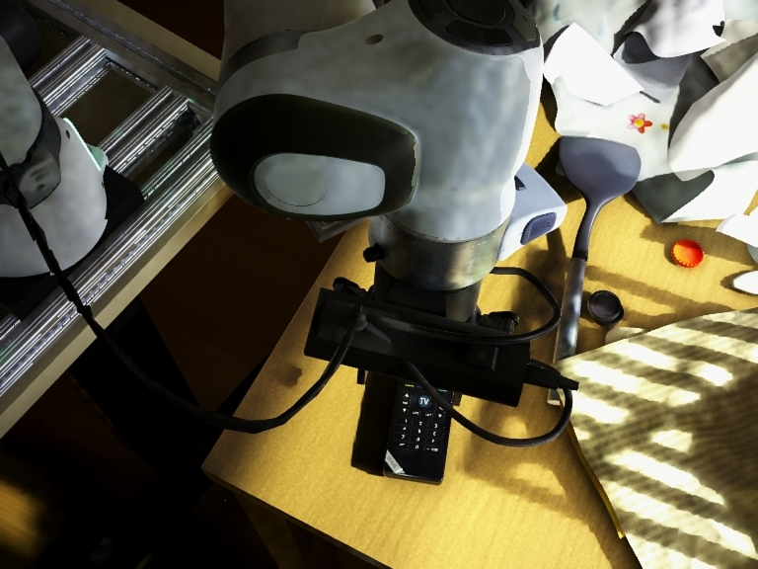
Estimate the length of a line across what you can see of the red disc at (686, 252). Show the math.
Real size ≈ 3.2 cm
Opposite edges: (672, 248), (702, 258)
Size in the image = √((702 - 672)² + (258 - 248)²) = 32 px
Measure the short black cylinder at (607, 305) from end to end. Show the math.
Real size ≈ 3.3 cm
Opposite edges: (587, 305), (620, 305)
Size in the image = 620 - 587 = 33 px
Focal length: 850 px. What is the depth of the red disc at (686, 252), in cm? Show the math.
Distance = focal length × real size / size in the image = 850 × 3.2 / 32 = 85.0 cm
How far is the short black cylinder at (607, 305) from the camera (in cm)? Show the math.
Distance = focal length × real size / size in the image = 850 × 3.3 / 33 = 85.0 cm
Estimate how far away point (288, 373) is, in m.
0.830
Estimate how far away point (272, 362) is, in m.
0.836
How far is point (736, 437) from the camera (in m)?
0.761
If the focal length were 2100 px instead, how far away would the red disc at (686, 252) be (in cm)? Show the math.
Distance = focal length × real size / size in the image = 2100 × 3.2 / 32 = 210.0 cm
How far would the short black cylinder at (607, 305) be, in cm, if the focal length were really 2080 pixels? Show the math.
Distance = focal length × real size / size in the image = 2080 × 3.3 / 33 = 208.0 cm
